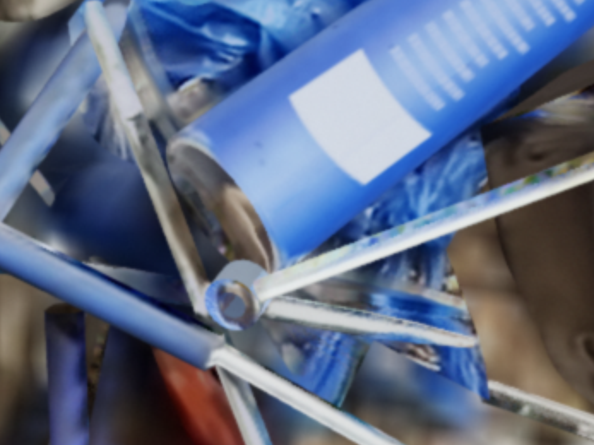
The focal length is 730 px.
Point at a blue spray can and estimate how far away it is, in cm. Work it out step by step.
Pixel: (406, 43)
Edges: (362, 2), (464, 129)
Size in pixels = sqrt((464 - 362)**2 + (129 - 2)**2) = 163 px
Actual size ~ 5.8 cm
Distance from the camera = focal length * actual size / size in pixels = 730 * 5.8 / 163 = 26.0 cm
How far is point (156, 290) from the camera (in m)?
0.264
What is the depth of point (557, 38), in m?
0.267
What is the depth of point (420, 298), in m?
0.274
